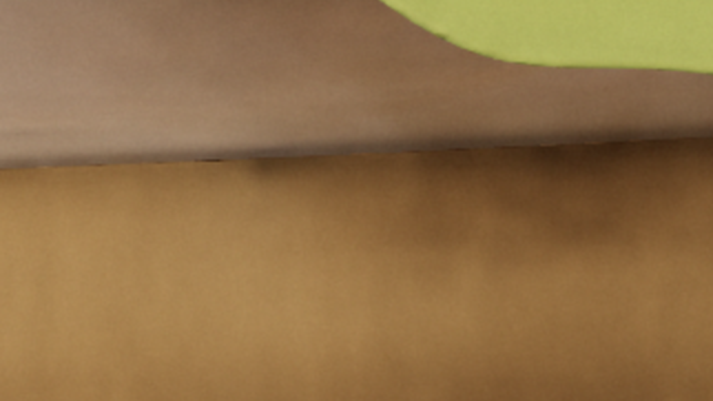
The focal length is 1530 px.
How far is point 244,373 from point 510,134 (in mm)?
46

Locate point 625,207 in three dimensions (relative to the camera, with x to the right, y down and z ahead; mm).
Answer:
(34, 1, 200)

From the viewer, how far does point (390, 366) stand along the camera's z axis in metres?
0.20

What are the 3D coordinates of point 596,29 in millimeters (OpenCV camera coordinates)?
(15, -11, 98)

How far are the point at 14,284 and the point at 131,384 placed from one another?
0.02 m

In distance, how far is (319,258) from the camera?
198 mm

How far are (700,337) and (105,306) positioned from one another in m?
0.08

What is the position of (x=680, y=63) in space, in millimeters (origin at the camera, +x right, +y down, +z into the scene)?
(20, -9, 98)

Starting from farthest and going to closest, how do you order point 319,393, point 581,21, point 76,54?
1. point 319,393
2. point 76,54
3. point 581,21

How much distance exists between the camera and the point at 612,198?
20.1 centimetres

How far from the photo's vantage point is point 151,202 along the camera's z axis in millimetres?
199

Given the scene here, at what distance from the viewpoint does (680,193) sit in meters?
0.20

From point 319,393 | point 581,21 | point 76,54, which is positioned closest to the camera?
point 581,21

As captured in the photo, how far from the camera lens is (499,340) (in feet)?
0.65

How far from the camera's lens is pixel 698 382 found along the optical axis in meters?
0.20

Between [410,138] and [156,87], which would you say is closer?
[156,87]

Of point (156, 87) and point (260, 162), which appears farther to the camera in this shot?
point (260, 162)

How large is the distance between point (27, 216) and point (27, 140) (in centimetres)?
1.4

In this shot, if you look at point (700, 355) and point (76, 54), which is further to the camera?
point (700, 355)

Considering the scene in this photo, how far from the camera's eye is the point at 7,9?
0.13 meters

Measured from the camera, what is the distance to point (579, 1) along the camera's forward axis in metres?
0.10

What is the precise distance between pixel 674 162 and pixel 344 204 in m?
0.04
